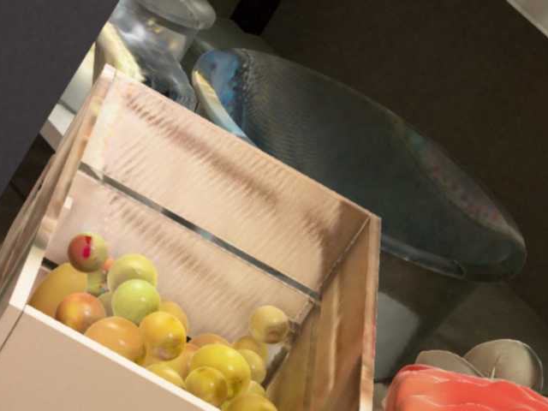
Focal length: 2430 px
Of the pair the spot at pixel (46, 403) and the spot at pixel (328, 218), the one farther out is the spot at pixel (328, 218).
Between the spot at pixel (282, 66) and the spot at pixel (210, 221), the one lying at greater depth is the spot at pixel (282, 66).
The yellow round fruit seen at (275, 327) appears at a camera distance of 2.09 metres.
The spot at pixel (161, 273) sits 2.13 metres from the camera.
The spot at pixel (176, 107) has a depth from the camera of 2.08 metres.
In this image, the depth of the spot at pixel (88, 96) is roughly 2.05 metres.
